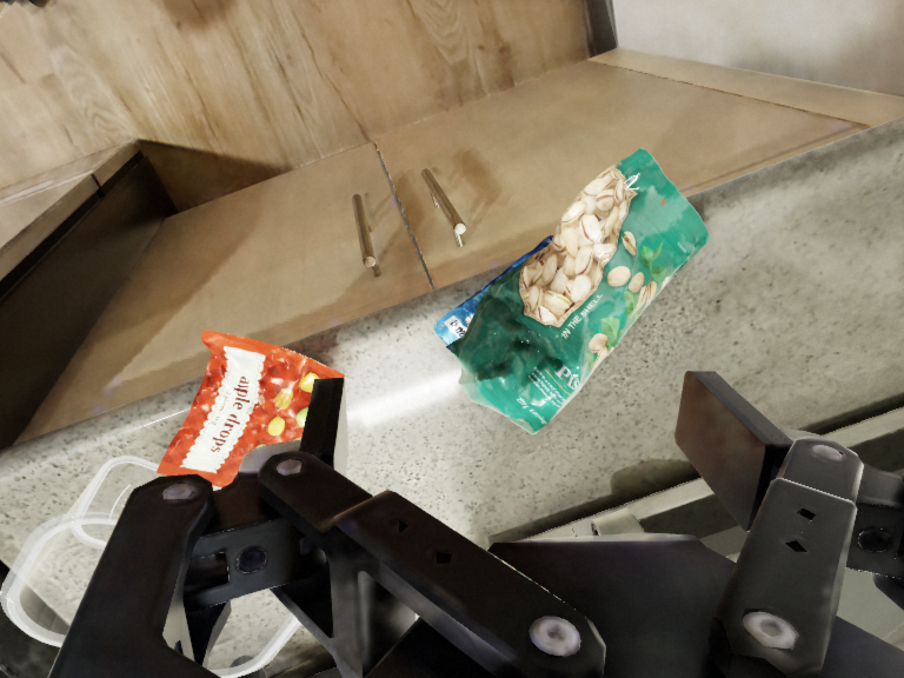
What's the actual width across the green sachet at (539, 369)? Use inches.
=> 3.2 inches.
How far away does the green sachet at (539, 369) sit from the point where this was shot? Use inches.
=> 16.2 inches.
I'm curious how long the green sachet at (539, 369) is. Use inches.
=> 7.6 inches.
